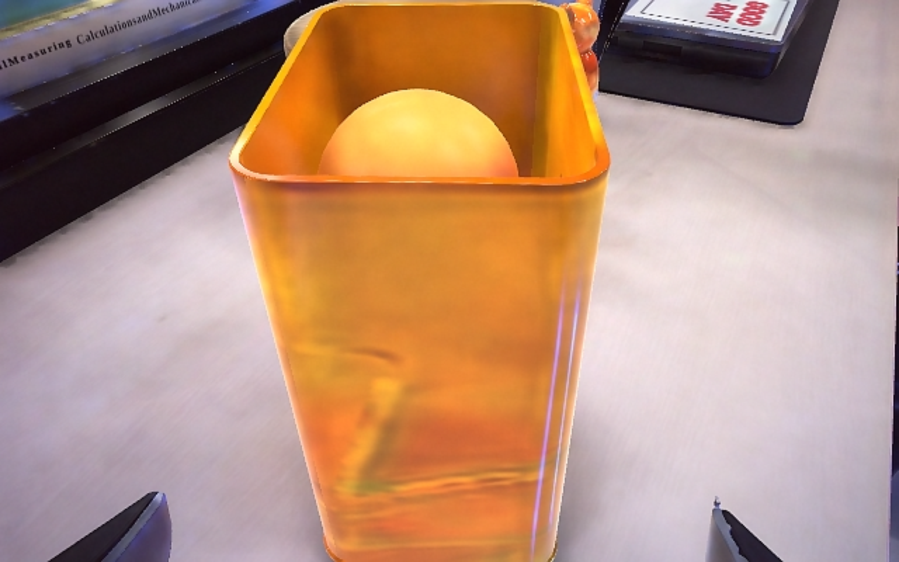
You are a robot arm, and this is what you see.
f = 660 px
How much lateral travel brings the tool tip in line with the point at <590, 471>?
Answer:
right by 41mm
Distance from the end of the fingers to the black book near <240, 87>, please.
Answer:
308mm
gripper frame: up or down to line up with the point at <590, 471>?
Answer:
down
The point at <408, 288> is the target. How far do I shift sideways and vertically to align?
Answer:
left by 4mm / up by 35mm
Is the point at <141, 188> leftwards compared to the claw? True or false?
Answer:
true
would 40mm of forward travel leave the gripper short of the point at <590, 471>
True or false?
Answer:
true
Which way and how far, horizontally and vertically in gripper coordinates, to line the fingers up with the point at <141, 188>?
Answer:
left by 157mm / down by 15mm
